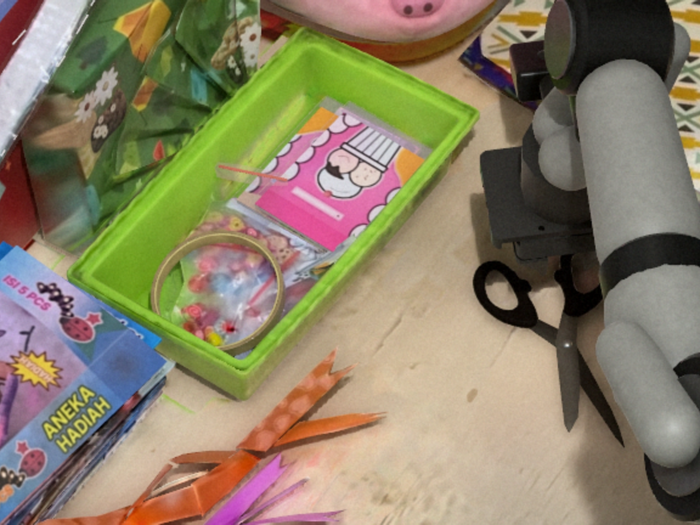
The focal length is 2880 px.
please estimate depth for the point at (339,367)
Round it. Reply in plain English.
I'd estimate 1.9 m.

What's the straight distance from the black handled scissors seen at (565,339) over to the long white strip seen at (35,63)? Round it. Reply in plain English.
Approximately 0.4 m.

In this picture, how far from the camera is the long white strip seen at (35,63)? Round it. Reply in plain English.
1.8 m.

